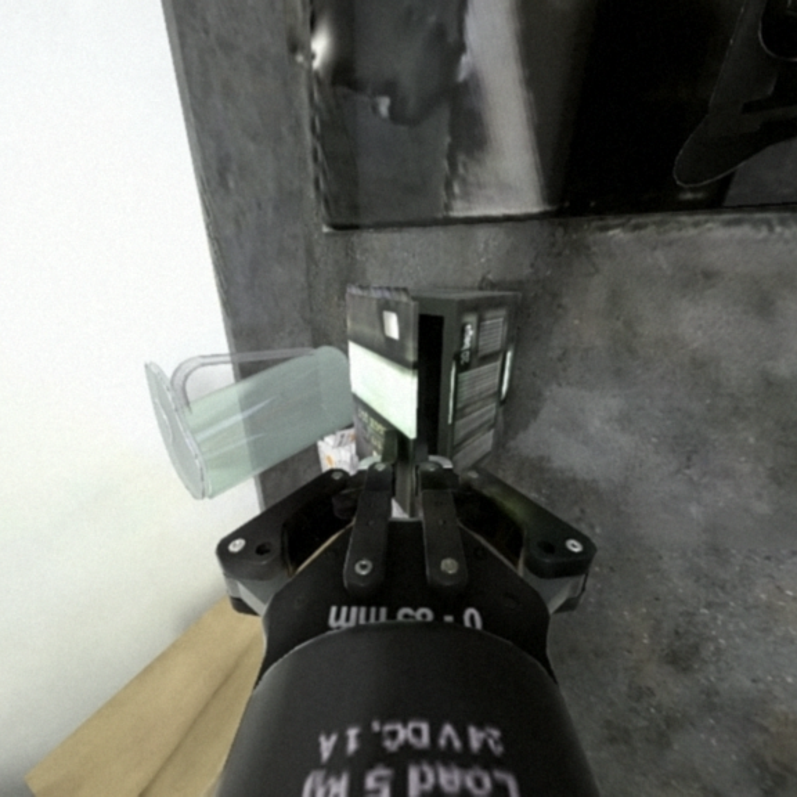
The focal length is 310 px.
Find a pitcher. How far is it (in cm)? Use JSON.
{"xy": [158, 386], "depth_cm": 26.2}
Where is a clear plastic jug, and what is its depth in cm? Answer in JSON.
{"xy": [274, 415], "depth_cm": 29.7}
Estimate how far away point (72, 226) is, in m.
0.251
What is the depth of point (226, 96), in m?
0.283
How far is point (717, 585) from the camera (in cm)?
19.3
